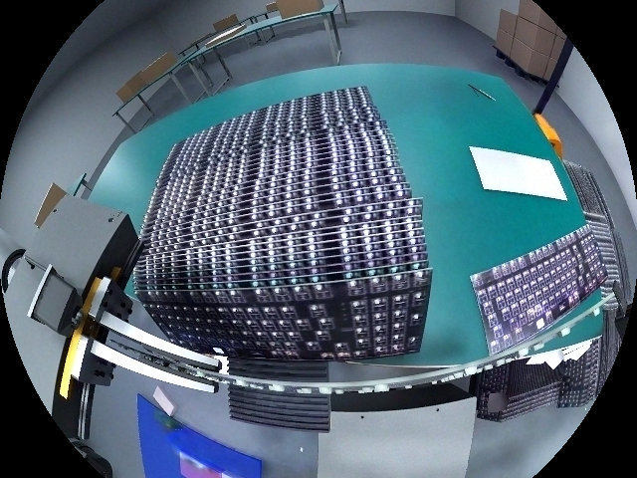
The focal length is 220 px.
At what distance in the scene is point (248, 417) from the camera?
22.1 cm

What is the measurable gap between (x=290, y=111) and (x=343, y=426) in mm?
845

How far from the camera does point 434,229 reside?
0.297 metres

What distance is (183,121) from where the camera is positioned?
68.7 cm

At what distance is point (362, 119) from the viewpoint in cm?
24.0

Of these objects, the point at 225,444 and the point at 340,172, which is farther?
the point at 225,444

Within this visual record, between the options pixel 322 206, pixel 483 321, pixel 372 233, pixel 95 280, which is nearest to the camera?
pixel 95 280

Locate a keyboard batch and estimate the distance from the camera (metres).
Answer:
(214,147), 0.286 metres

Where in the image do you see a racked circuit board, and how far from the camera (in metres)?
[286, 241], 0.194 metres

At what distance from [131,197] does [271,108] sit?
2.069 ft

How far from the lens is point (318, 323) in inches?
8.11

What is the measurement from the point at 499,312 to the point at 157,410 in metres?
1.840

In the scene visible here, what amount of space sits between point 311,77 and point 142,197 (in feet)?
2.160

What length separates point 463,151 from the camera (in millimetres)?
341

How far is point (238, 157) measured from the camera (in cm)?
26.3

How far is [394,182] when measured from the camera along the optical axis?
0.652ft

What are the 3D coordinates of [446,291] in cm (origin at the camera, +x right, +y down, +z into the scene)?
(17.2, 7.0, 25.8)

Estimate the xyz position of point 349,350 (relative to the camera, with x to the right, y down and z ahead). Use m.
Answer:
(0.035, 0.124, 0.224)

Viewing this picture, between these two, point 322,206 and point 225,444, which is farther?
point 225,444
